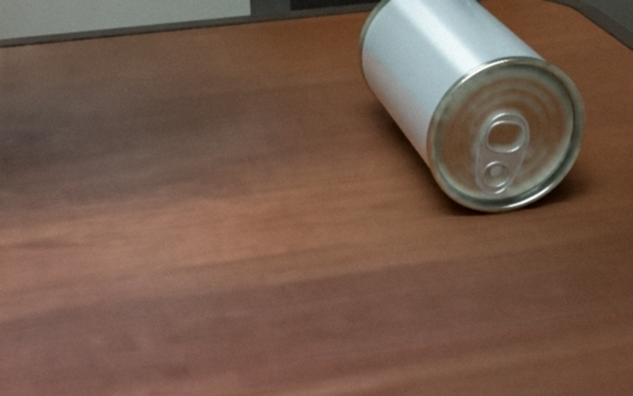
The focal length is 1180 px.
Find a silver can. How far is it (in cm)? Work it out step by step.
Position in the image: (462, 55)
Edge pixels: (408, 138), (530, 48)
Apparent span = √((530 - 408)² + (138 - 48)²) = 152 px
Physical span ≈ 5.0 cm
Distance from the camera = focal length × physical span / apparent span = 1180 × 5.0 / 152 = 38.8 cm
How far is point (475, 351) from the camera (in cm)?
32.1
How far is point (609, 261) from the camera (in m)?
0.36
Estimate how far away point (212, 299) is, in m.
0.35
